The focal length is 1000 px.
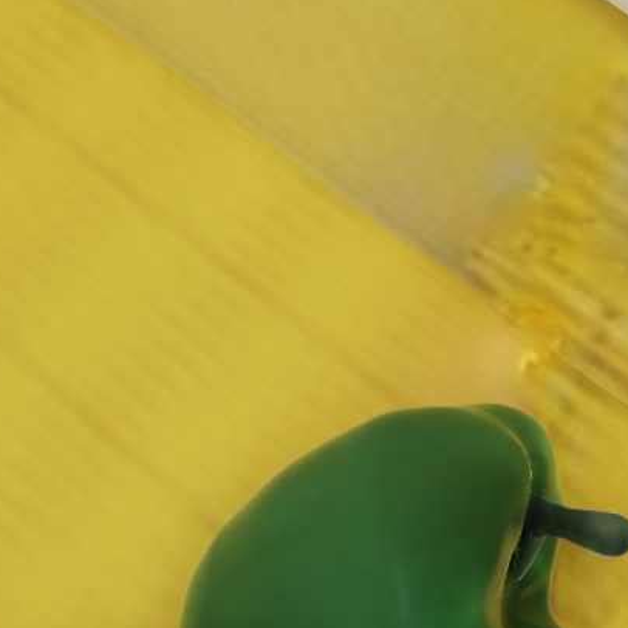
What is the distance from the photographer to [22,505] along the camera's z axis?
20.6cm

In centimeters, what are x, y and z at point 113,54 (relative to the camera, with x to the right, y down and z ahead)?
(-4.8, -6.2, 25.2)

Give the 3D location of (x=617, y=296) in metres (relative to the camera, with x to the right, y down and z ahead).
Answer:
(0.061, -0.004, 0.198)

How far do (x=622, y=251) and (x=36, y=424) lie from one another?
0.126 metres

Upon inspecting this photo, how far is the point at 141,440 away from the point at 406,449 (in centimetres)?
8.5

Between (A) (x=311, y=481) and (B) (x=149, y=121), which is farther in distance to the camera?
(B) (x=149, y=121)

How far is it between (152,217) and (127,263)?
13 millimetres

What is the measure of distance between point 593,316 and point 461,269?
31 mm

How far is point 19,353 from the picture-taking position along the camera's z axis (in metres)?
0.220

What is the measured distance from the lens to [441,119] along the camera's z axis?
209 mm

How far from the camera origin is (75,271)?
22.8 centimetres

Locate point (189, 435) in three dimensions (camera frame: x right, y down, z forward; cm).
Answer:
(-2.6, 2.6, 20.9)

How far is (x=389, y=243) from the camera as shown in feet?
0.736

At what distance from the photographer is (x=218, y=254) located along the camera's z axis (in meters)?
0.227

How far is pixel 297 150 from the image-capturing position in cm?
23.6

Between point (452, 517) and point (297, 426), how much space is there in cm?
7.7

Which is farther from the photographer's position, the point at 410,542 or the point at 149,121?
the point at 149,121

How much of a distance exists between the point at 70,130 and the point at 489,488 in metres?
0.149

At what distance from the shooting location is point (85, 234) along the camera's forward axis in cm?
23.1

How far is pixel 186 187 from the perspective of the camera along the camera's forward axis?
0.235 m

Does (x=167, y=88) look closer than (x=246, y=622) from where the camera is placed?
No
